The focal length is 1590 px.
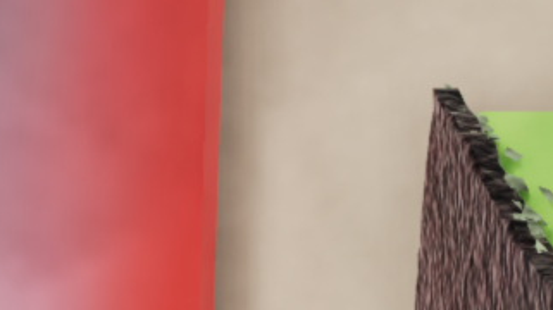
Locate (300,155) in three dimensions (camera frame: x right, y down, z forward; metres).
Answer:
(0.002, 0.000, 0.123)

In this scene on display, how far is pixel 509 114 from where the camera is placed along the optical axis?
0.304ft

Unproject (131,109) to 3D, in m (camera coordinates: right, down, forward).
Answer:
(-0.010, -0.003, 0.110)

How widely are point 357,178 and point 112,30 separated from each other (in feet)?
0.084

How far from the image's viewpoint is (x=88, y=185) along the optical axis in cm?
11.2

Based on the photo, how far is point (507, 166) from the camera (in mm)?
85

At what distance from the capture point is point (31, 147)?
0.363ft

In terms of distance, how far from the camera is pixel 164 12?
0.356ft

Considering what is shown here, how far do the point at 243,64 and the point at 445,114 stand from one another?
32 mm

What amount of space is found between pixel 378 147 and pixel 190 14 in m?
0.022

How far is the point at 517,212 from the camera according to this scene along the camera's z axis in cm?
7.8

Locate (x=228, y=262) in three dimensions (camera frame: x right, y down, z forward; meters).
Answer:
(-0.004, 0.009, 0.126)

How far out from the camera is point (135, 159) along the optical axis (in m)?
0.112

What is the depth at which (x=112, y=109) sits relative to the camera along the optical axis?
11.0cm

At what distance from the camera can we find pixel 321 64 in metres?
0.121
